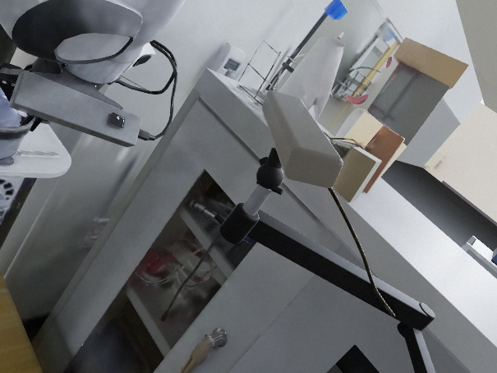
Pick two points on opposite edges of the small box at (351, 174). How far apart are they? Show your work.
Real span ≈ 8.8 cm
Opposite edges: (339, 193), (367, 152)
Span in pixels = sqrt((367 - 339)^2 + (193 - 152)^2) = 50 px
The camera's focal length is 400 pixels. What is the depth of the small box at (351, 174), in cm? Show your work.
Distance from the camera = focal length * real span / span in pixels = 400 * 8.8 / 50 = 70.4 cm
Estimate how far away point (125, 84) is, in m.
0.52
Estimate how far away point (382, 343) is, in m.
0.60
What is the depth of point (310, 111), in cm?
70.4
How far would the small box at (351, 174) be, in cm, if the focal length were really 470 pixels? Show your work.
Distance from the camera = focal length * real span / span in pixels = 470 * 8.8 / 50 = 82.7 cm
